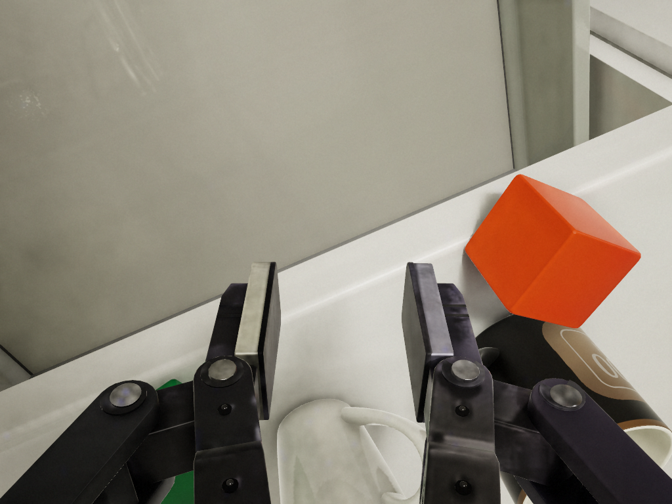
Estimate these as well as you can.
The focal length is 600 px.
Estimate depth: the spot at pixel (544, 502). 4.7 inches
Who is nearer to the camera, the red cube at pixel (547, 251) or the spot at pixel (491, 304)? the red cube at pixel (547, 251)
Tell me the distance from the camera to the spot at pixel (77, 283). 19.5 inches
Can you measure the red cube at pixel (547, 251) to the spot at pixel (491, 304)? 3.5 inches
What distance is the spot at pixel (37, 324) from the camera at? 20.1 inches
